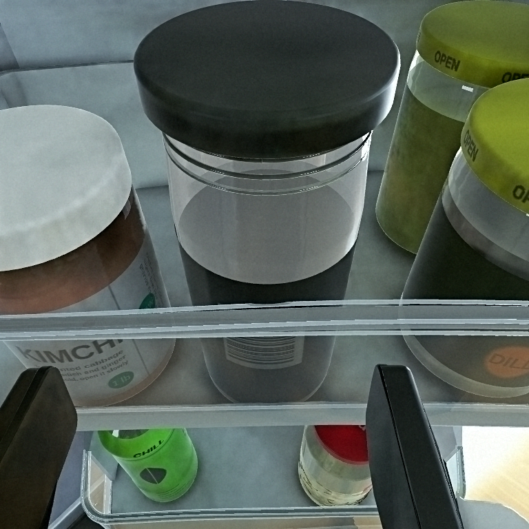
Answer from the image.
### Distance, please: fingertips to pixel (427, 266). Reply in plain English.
It's 130 millimeters.

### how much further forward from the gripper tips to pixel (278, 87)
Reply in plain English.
Something like 35 millimeters.

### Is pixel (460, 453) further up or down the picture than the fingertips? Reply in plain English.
In the picture, pixel (460, 453) appears further down.

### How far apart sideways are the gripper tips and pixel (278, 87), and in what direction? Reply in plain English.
My estimate is 13 millimeters to the right.

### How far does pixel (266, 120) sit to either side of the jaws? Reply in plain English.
Roughly 10 millimeters to the right for pixel (266, 120).

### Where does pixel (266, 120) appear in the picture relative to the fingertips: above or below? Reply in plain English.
Pixel (266, 120) appears above the fingertips in the picture.

